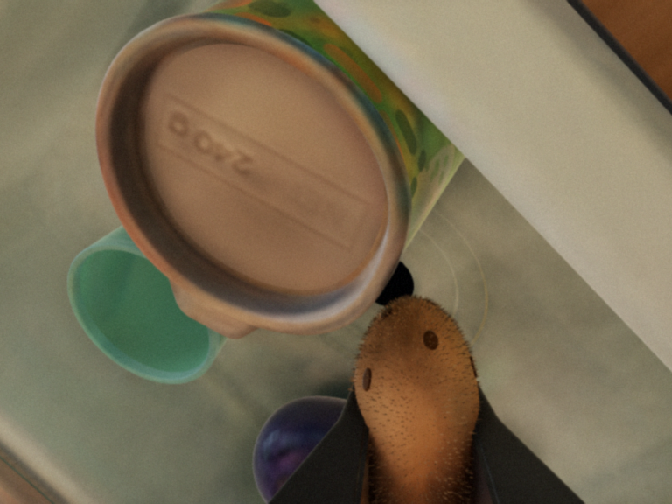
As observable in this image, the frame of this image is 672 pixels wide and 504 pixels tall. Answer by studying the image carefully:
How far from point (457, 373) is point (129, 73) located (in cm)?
9.0

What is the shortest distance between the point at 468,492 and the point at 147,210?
0.090 m

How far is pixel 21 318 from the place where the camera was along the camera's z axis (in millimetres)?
260

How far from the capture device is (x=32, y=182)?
0.887ft

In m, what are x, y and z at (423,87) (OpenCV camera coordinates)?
(0.014, -0.027, 0.138)

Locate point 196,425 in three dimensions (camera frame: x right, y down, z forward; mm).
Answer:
(-45, 56, 277)

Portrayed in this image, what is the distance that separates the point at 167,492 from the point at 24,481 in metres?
0.042

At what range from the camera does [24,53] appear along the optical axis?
19.3 centimetres

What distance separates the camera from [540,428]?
24.6cm

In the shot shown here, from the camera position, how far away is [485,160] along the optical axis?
141 mm

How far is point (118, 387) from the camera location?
0.268 meters

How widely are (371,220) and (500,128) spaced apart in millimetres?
34

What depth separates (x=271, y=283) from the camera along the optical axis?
0.180 metres

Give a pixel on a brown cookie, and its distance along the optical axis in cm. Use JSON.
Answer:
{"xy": [422, 409], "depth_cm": 17.5}

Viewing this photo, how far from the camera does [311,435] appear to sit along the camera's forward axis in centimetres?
24.4

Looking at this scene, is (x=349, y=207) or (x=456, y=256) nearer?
(x=349, y=207)

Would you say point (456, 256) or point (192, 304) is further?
point (456, 256)

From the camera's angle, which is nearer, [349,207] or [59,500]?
[349,207]
